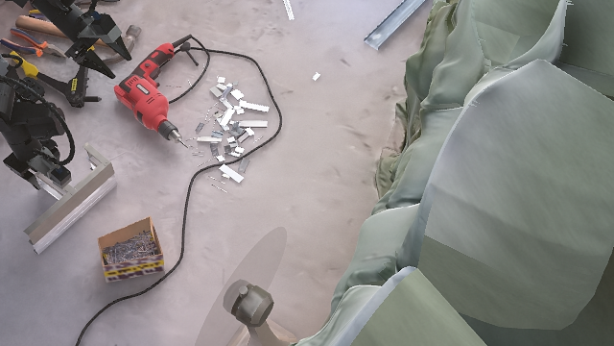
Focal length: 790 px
The actual distance between the loose rivets at <127, 258> and the long silver channel at <388, 25> is close to 3.1 ft.
The actual distance between the red power drill at <144, 90> and the point at <130, 276> is close to 1.6 ft.
The actual distance between the point at <252, 291> and the point at <238, 91> is close to 2.4 ft.
